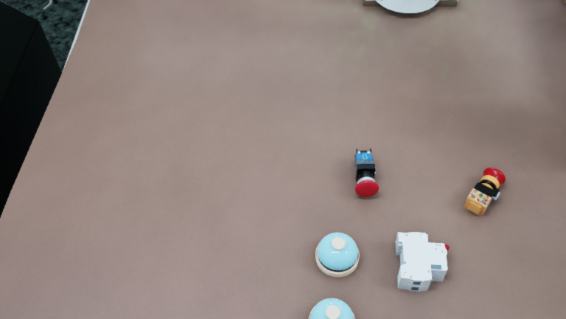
Euclidean the blue bell at (333, 252)–the spot at pixel (10, 17):
128.1 cm
measured distance the spot at pixel (533, 130) to the white block at (428, 268):
36.8 cm
the spot at pixel (318, 22) distance to camera:
122.2 cm
3D dist the spot at pixel (169, 30) to the spot at pixel (177, 83):
15.9 cm
measured depth of the blue bell at (333, 252):
84.7 cm
the white block at (428, 268)/the spot at pixel (10, 17) farther from lens:
the spot at pixel (10, 17)
Euclidean the spot at pixel (318, 22)–the spot at pixel (57, 168):
59.1 cm
depth at the spot at pixel (533, 130):
102.9 cm
